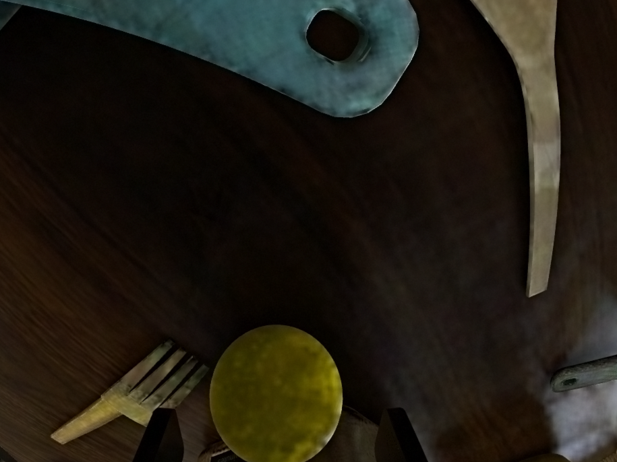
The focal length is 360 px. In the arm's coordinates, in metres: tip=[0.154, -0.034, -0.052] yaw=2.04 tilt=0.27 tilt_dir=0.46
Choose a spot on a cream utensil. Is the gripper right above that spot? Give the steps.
Cream utensil: at (116, 394)
Going straight down, the gripper lands at: (279, 351)
Gap right in the picture ~ -0.069 m
Gap up in the picture ~ -0.017 m
Picture right, in the arm's axes = (cos(yaw), sin(yaw)) = (cos(2.04), sin(2.04)) = (-0.452, 0.892)
Picture up, in the arm's axes = (-sin(yaw), cos(yaw)) = (-0.892, -0.452)
Move = gap right * picture right + gap up * picture up = -0.069 * (-0.452, 0.892) + (-0.017) * (-0.892, -0.452) = (0.046, -0.054) m
Target = tip + move = (0.154, -0.034) + (0.046, -0.054) = (0.200, -0.088) m
Length of the move = sqrt(0.046**2 + (-0.054)**2) = 0.071 m
Lined up (within 0.02 m)? 0.071 >= 0.02, so no
